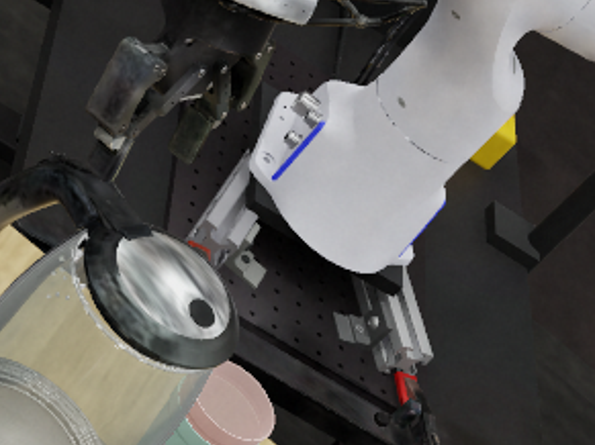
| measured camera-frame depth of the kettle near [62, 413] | 5 feet |
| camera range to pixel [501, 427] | 7 feet |
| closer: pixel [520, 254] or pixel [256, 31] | pixel [256, 31] |
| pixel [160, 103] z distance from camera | 4 feet |
